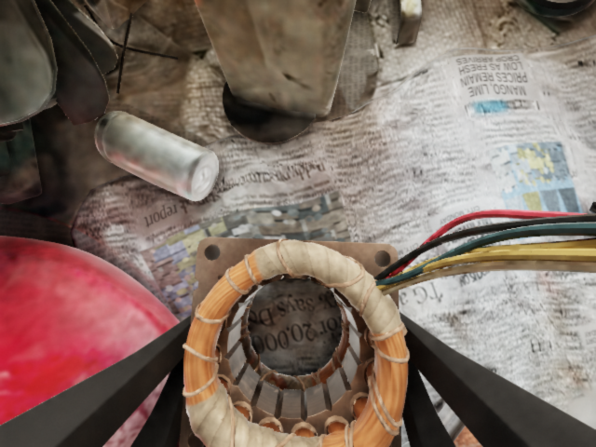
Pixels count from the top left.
Estimate the camera's range to the wound stator near 317,408. About 3.7 in.
Estimate the camera's range to the surface at 567,232. About 1.5 in.
Estimate the camera's range to the surface at 30,341. About 3.8 in.
Estimate the camera's range to the silver capacitor near 193,182. About 4.8 in.
Estimate the camera's range to the surface at 426,428. About 3.3 in.
Estimate the camera's range to the surface at 530,14. About 6.1 in.
